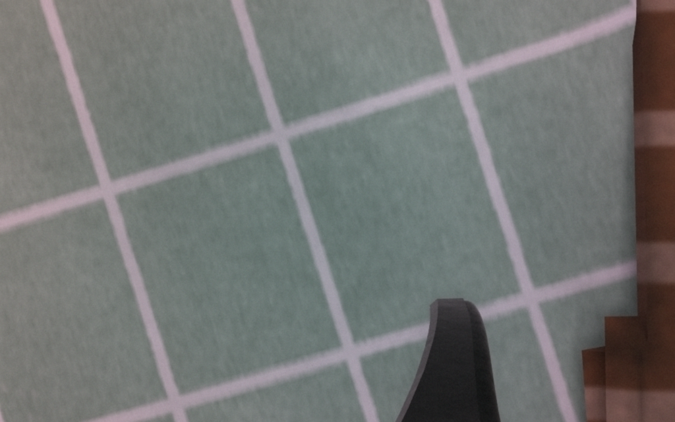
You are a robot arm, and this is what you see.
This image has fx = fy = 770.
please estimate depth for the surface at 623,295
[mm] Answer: 154
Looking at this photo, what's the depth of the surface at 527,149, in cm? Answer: 15.6
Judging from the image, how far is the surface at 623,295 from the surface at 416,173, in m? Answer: 0.048
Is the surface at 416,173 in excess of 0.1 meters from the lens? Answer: Yep.
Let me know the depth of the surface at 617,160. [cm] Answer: 15.3
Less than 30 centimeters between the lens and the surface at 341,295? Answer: Yep.
